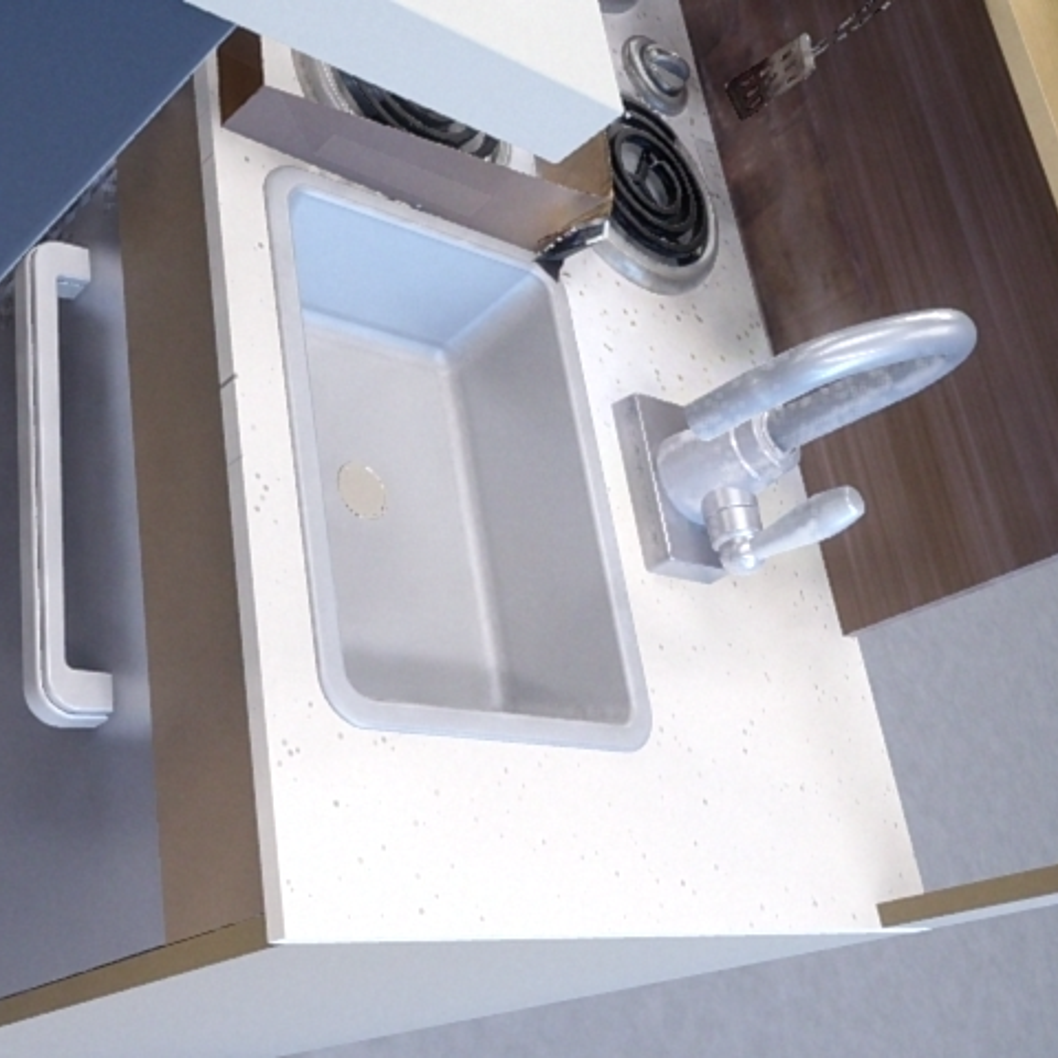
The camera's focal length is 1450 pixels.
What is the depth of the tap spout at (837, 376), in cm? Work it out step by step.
Real size ≈ 11.2 cm
Edge pixels: (701, 439), (969, 317)
Size in pixels = √((969 - 701)² + (439 - 317)²) = 294 px
Distance from the camera = focal length · real size / size in pixels = 1450 · 11.2 / 294 = 55.2 cm
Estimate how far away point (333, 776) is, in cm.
53.6
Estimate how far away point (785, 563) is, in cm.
77.1
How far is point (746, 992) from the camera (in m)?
1.530
